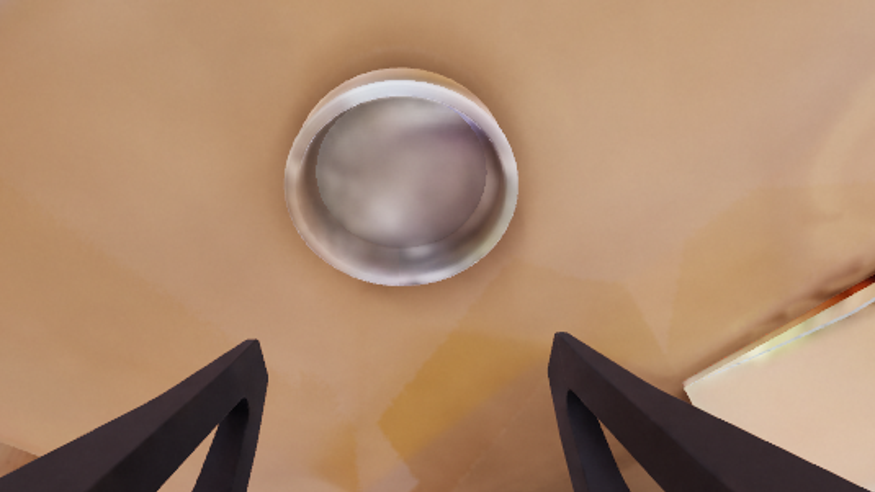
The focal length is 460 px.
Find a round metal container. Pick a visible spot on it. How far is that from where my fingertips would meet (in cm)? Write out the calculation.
Where the fingertips would meet: pixel (407, 355), depth ≈ 12.0 cm
Round metal container: pixel (439, 172), depth ≈ 17.2 cm
Forward = object depth − fingertip depth = 17.2 − 12.0 = 5.2 cm
Right of the fingertips ≈ 1.0 cm
Down from the fingertips ≈ -6.0 cm
Distance = √(forward² + right² + down²) = √(5.2² + 1.0² + (-6.0)²) = 8.0 cm
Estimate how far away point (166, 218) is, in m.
0.186
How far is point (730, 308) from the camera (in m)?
0.232
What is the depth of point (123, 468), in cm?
6.4
